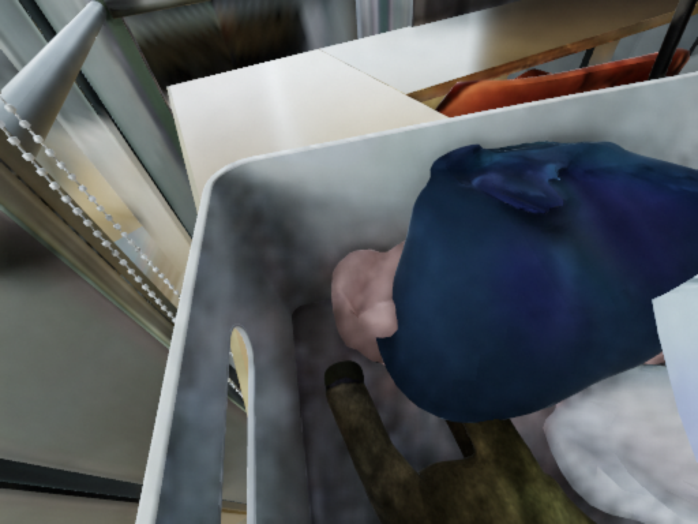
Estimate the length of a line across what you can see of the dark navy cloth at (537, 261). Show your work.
True size ≈ 16.7 cm
Opposite edges: (537, 141), (537, 410)
Apparent size = 410 − 141 = 269 px
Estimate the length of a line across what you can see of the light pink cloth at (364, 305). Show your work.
True size ≈ 8.4 cm
Opposite edges: (360, 352), (369, 249)
Apparent size = √((369 − 360)² + (352 − 249)²) = 103 px
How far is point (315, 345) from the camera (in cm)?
27.1
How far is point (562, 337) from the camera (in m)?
0.138
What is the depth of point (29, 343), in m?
0.198
